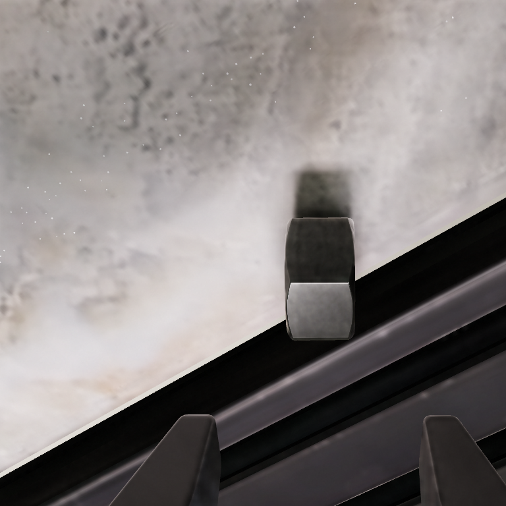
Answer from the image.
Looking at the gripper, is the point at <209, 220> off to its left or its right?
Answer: Left.
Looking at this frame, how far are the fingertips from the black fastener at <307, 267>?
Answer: 1.2 inches.
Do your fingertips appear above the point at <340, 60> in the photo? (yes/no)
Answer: No.
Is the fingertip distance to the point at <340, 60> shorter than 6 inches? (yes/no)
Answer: Yes.
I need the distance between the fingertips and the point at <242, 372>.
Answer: 2.6 inches.
